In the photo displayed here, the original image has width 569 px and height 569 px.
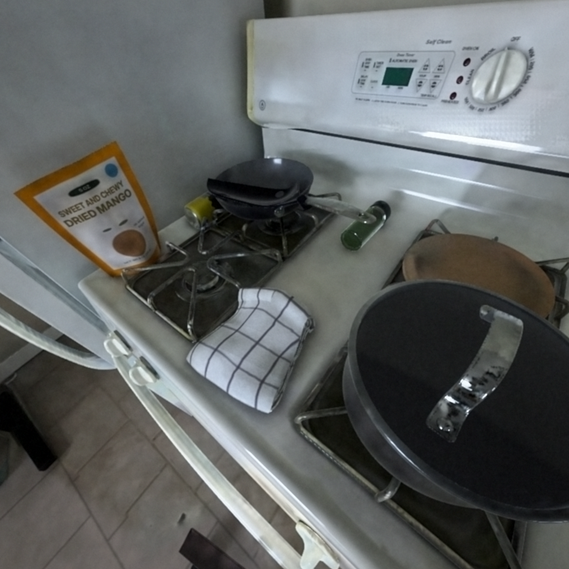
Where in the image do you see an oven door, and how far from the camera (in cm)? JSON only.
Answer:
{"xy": [267, 539], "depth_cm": 28.1}

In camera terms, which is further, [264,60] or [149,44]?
[264,60]

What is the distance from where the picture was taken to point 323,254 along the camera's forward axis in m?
0.463

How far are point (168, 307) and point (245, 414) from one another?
23.8 cm

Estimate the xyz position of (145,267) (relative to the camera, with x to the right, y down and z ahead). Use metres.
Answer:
(-0.245, -0.026, 0.414)

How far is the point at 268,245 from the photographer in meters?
0.507

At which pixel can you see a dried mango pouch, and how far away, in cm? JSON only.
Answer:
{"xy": [88, 203], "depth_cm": 35.4}

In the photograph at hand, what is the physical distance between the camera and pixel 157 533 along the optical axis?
2.669ft

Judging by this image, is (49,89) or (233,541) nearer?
(49,89)

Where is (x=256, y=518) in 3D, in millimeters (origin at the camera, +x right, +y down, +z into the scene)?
(-40, 327, 297)

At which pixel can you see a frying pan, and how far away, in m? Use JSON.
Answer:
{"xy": [273, 172], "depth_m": 0.577}

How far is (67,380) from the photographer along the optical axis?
1260 millimetres

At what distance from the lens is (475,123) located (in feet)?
1.257

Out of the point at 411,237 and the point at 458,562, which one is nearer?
the point at 458,562

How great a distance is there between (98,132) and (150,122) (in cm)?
9.8

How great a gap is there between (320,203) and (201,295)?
0.257 meters

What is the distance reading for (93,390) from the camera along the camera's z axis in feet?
3.983

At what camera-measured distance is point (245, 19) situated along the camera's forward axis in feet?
1.824

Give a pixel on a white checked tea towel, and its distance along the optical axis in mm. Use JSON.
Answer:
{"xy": [271, 335], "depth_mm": 299}

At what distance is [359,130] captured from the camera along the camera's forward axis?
0.479 m

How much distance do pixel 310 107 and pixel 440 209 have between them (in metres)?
0.334

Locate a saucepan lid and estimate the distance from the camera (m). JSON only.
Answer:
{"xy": [514, 449], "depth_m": 0.133}
